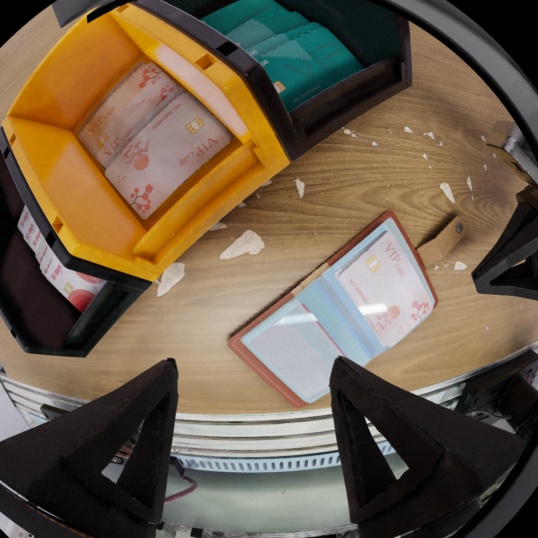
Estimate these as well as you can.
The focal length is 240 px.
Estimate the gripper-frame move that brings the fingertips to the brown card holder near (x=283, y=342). The TCP reaches the brown card holder near (x=283, y=342) after a tool-frame translation of 25 mm to the right, 44 mm down and 78 mm forward.
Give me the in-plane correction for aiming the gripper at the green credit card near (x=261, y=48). The sideways and vertical offset from the gripper's axis to the green credit card near (x=261, y=48) is 7 mm to the right and 183 mm up.
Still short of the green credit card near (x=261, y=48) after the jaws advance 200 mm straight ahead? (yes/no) No
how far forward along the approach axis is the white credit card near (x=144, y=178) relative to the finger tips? Looking down the gripper's axis, the fingertips are behind the white credit card near (x=144, y=178) by 98 mm.
